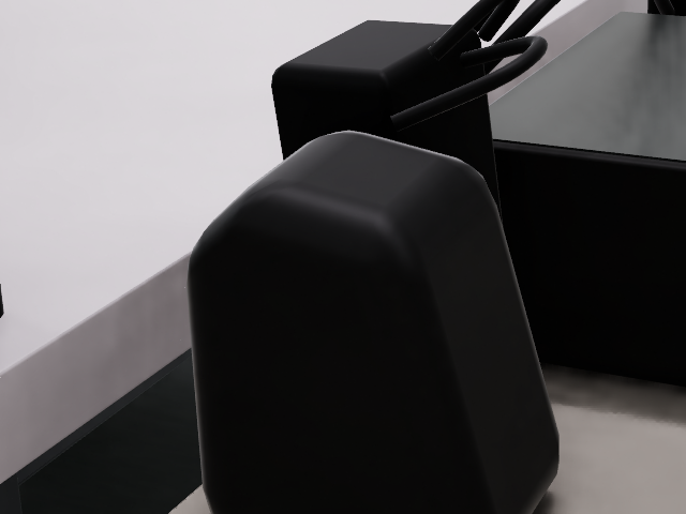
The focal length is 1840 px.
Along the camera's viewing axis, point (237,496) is 38 centimeters out.
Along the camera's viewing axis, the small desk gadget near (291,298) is 36 centimeters out.
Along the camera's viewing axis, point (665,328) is 45 centimeters out.
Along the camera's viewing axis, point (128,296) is 43 centimeters out.
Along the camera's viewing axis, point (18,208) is 49 centimeters out.
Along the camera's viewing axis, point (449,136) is 42 centimeters out.
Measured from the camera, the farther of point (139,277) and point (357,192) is point (139,277).
